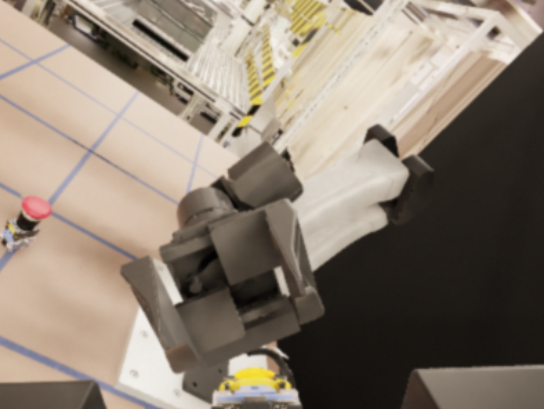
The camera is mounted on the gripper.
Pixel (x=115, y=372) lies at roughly fifty-two centimetres from the camera.
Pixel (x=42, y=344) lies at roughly forty-eight centimetres from the camera.
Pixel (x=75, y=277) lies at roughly fifty-nine centimetres from the camera.
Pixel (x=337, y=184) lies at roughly forty-seven centimetres from the camera.
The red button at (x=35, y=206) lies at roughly fifty-two centimetres from the camera.
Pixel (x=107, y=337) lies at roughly fifty-five centimetres from the camera.
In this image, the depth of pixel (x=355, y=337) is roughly one hundred twenty-eight centimetres.
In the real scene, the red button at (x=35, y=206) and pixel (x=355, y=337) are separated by one hundred two centimetres, point to point.
